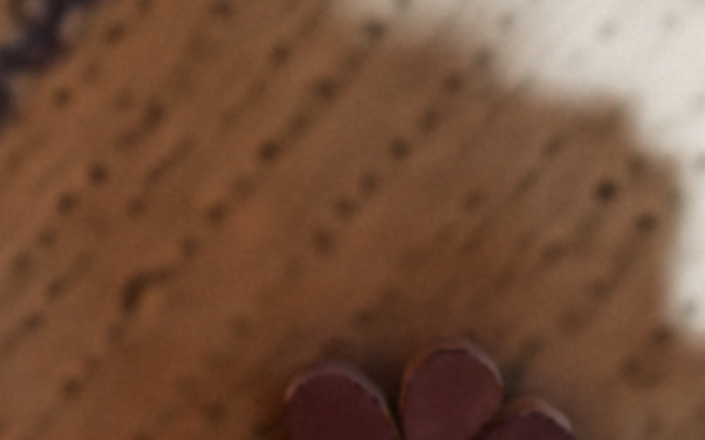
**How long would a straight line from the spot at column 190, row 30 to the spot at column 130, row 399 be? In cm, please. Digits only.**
4.0

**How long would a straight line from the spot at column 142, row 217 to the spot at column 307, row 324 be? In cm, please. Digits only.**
2.1

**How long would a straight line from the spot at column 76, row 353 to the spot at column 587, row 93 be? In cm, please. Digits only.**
5.9

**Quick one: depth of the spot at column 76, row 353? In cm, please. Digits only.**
19.6

